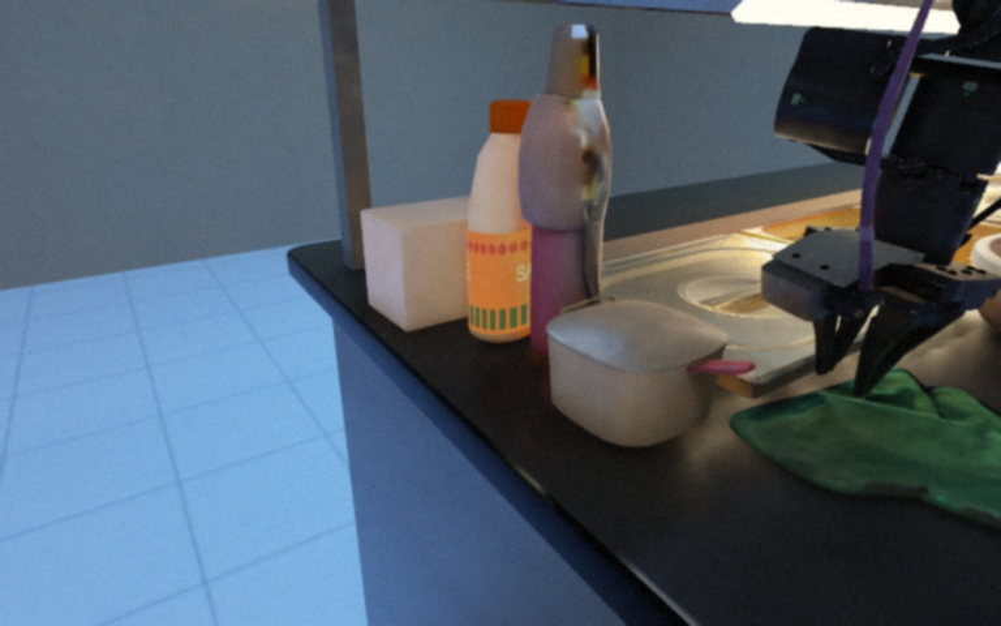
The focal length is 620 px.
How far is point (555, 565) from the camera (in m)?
0.515
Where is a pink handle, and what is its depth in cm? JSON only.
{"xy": [714, 364], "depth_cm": 37.6}
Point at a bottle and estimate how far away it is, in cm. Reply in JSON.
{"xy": [574, 210], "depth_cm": 45.8}
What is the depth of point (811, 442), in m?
0.394
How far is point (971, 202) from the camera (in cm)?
36.5
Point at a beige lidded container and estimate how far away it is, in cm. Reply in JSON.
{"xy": [632, 415], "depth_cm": 38.3}
